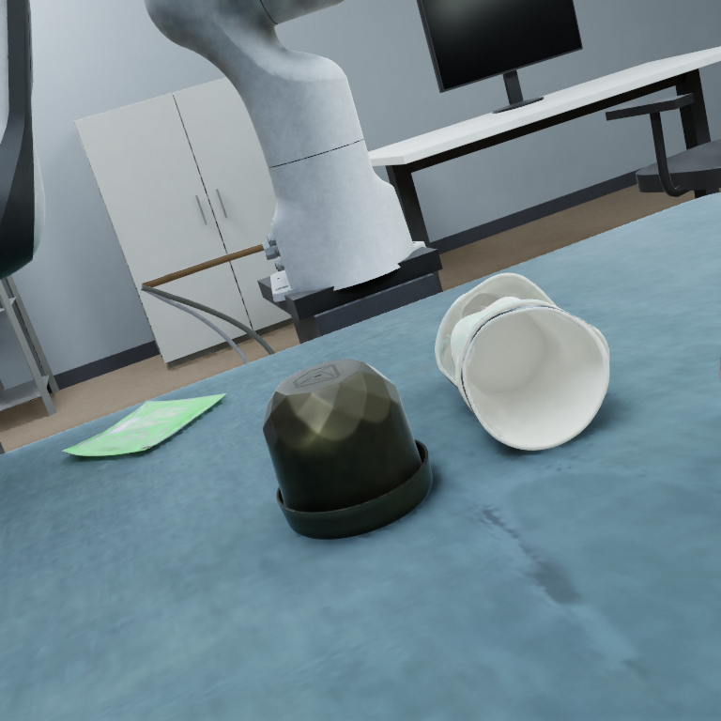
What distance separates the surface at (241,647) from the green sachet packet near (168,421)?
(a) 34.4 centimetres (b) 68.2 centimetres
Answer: (a) 34.4 centimetres
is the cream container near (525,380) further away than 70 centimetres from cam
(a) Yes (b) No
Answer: (b) No
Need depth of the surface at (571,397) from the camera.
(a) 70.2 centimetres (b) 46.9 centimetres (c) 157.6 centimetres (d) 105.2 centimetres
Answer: (b) 46.9 centimetres
